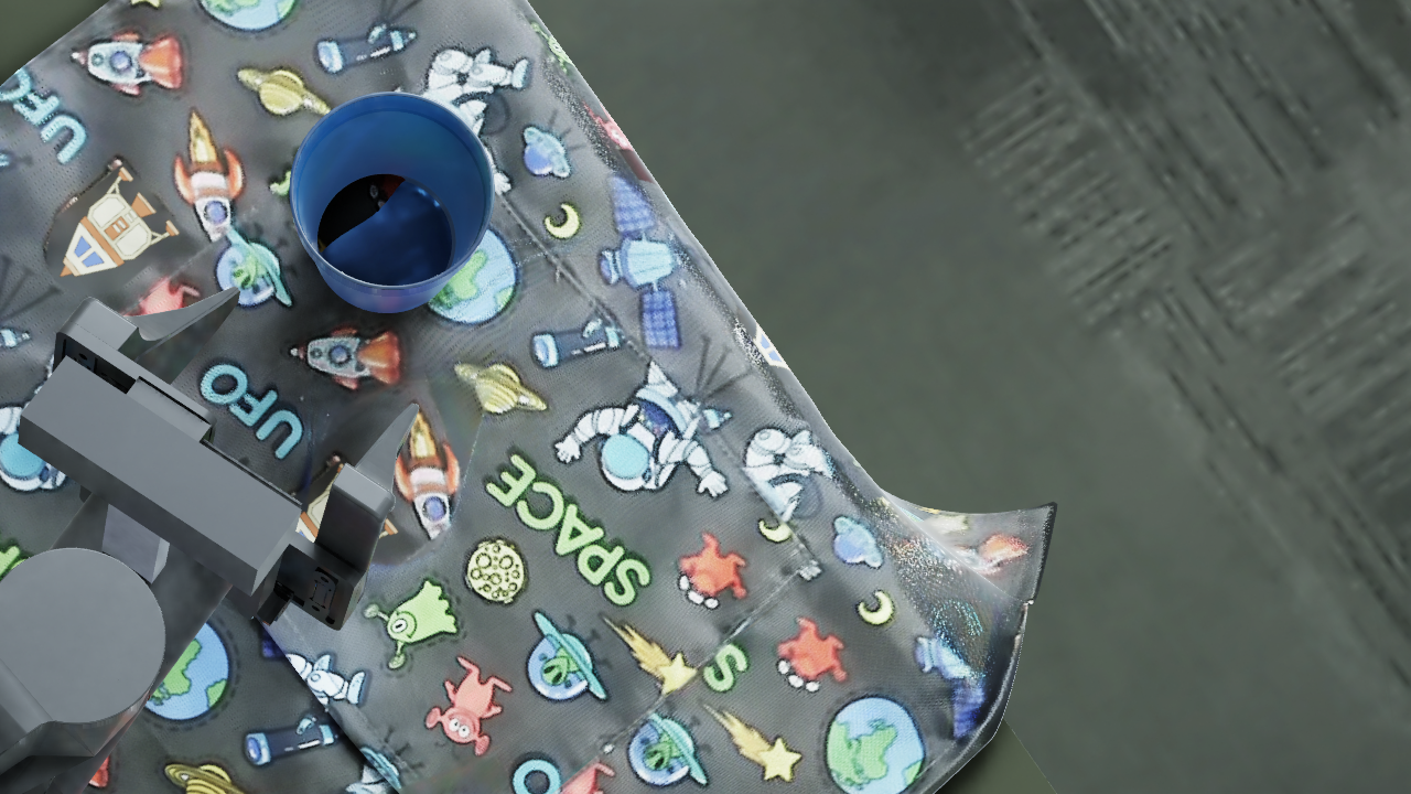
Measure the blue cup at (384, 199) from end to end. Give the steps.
Real size ~ 7.7 cm
Endpoints: (317, 267), (464, 121)
Size in the image = sqrt((464 - 317)**2 + (267 - 121)**2) = 207 px
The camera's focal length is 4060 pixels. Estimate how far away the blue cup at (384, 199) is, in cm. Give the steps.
Depth = focal length * real size / size in the image = 4060 * 7.7 / 207 = 151.0 cm
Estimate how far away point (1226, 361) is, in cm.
237.8
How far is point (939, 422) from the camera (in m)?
2.354
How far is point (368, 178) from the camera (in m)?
1.564
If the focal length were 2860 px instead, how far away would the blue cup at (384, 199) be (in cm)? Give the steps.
Depth = focal length * real size / size in the image = 2860 * 7.7 / 207 = 106.4 cm
